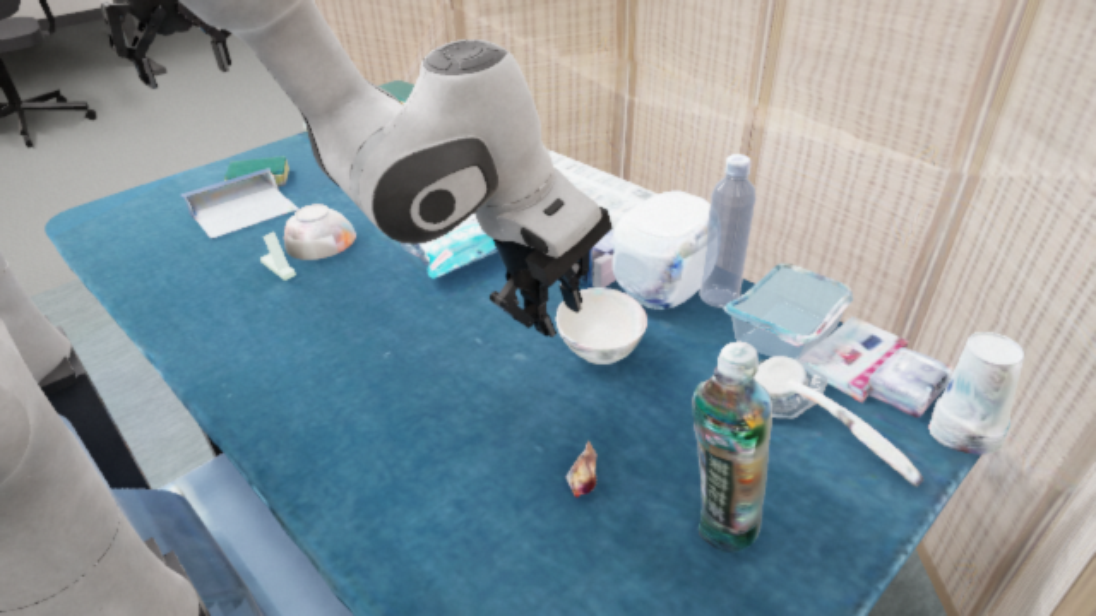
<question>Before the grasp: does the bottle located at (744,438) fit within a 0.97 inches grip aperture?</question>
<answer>No.</answer>
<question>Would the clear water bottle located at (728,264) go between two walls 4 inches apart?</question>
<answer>Yes.</answer>
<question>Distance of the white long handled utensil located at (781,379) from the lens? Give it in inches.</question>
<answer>32.6 inches.</answer>
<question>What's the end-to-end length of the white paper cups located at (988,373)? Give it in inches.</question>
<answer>5.3 inches.</answer>
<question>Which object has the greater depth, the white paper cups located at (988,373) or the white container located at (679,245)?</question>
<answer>The white container.</answer>
